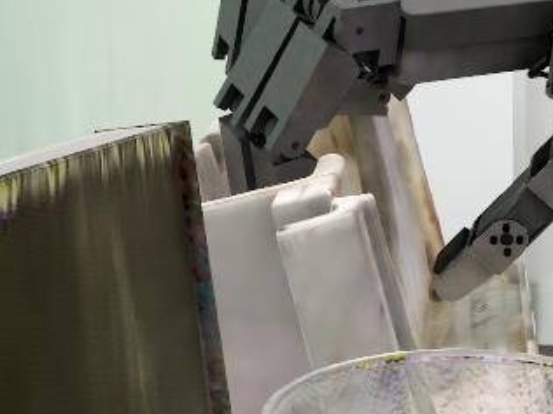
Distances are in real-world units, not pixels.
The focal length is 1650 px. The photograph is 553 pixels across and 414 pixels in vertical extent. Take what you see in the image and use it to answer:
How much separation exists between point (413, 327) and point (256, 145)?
0.15m

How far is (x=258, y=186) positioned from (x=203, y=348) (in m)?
0.24

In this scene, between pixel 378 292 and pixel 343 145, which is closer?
pixel 378 292

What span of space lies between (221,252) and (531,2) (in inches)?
6.98

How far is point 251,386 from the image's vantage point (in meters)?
0.70

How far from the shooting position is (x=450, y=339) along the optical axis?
82.7 centimetres

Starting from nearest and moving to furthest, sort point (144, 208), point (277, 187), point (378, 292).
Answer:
1. point (144, 208)
2. point (378, 292)
3. point (277, 187)

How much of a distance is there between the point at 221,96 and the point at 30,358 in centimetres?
37.2

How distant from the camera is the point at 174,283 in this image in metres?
0.48

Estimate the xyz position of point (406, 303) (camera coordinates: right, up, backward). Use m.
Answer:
(0.063, -0.047, -0.798)

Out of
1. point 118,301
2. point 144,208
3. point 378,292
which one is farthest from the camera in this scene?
point 378,292

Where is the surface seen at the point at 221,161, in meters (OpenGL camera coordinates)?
(-0.026, 0.022, -0.791)

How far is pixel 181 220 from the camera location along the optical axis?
1.634ft

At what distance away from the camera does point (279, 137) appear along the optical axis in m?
0.70

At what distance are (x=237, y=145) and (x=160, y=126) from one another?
245mm

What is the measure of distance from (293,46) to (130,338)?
285mm

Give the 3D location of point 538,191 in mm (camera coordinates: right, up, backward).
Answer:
(115, 7, -721)

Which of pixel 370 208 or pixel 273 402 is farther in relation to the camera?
pixel 370 208

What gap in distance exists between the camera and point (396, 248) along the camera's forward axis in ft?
2.66

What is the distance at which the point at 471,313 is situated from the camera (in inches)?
33.78

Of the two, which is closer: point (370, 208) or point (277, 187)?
point (370, 208)

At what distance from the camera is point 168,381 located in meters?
0.47

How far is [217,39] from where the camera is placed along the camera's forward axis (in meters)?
0.79
